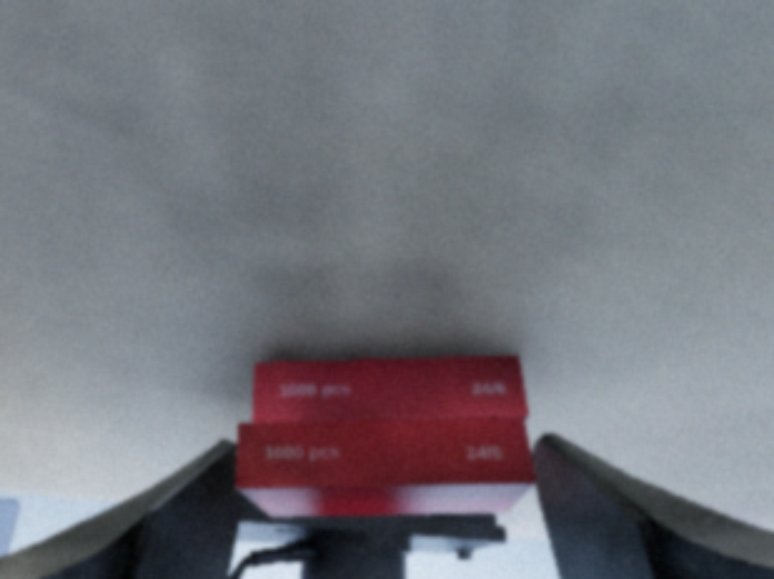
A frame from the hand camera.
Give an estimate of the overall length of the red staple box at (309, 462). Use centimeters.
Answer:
approximately 7.0 cm
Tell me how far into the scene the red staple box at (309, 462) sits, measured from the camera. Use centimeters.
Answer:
approximately 12.8 cm
